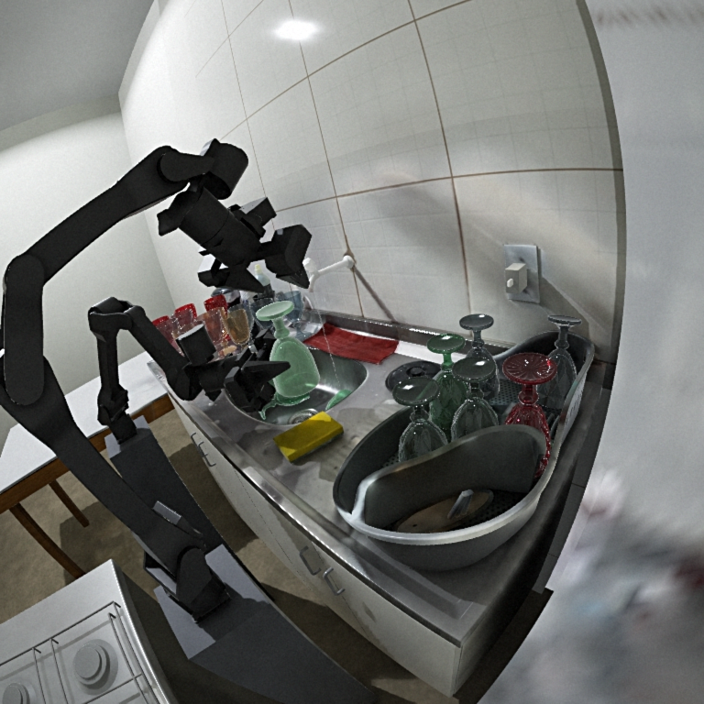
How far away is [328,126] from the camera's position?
770 millimetres

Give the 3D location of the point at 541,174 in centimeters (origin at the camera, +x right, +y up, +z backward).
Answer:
(32.8, 30.8, -49.5)

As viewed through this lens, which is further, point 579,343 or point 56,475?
point 56,475

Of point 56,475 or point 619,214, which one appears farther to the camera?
point 56,475

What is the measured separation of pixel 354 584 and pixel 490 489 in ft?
1.022

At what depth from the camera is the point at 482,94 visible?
48.7 centimetres

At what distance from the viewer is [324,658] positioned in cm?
47.9

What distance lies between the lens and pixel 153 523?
30.6 cm

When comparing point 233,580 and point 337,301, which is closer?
point 233,580

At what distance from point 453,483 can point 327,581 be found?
361mm

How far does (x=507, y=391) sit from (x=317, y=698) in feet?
2.618

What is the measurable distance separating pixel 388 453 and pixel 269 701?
0.954m

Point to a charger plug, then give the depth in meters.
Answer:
(513, 282), 0.569 meters

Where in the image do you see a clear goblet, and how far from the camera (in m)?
(424, 390), 0.454 m

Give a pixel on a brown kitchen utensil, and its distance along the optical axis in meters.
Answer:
(452, 511), 0.386 meters

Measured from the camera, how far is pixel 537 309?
2.053ft

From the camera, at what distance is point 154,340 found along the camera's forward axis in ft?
2.057

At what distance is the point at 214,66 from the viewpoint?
0.953 meters

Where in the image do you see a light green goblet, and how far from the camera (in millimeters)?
(302, 360), 590 millimeters

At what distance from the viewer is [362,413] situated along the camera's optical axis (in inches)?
27.76

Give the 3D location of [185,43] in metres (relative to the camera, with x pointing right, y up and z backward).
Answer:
(-0.737, 1.367, -1.005)
